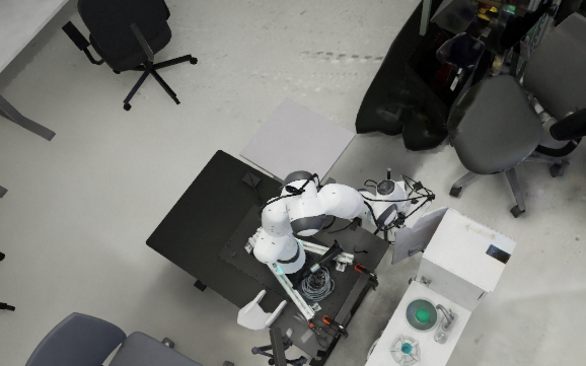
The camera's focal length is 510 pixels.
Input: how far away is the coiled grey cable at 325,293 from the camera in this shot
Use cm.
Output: 220 cm
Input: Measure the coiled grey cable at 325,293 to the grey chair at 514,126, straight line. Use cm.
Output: 139 cm
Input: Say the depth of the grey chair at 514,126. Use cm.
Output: 270 cm
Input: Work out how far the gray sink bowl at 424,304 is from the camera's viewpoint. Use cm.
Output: 243 cm
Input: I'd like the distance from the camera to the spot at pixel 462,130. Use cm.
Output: 273 cm
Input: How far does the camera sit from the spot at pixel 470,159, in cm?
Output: 265 cm
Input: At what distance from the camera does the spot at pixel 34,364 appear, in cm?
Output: 203 cm
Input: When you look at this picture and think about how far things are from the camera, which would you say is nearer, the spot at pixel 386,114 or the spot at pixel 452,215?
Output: the spot at pixel 452,215
